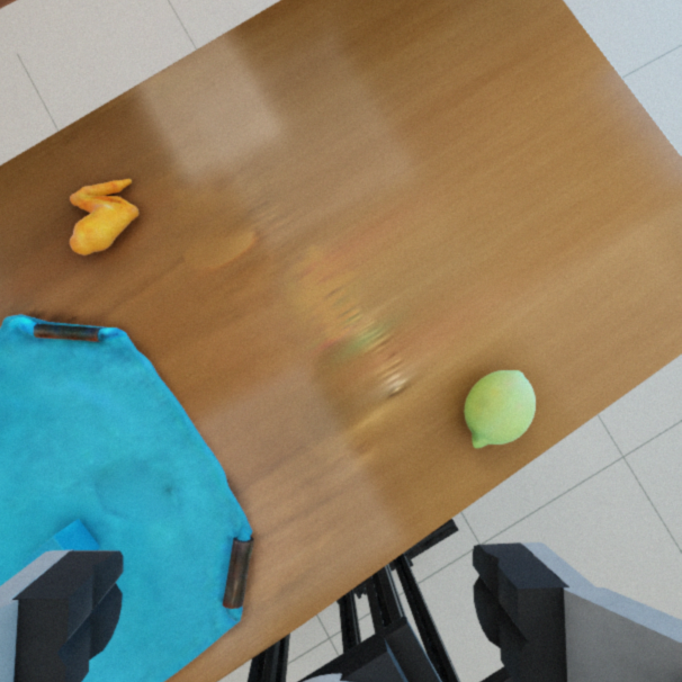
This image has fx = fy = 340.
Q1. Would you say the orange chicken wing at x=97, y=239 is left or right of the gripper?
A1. Left

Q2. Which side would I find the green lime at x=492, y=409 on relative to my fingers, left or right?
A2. Right

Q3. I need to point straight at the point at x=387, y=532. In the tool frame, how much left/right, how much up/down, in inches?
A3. Right by 2.6 in, then down by 3.9 in

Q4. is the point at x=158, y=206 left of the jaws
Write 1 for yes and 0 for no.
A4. 1

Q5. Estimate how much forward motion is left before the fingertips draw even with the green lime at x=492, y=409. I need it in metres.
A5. 0.166 m

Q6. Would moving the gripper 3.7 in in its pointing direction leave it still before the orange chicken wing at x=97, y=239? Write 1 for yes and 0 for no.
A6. 1

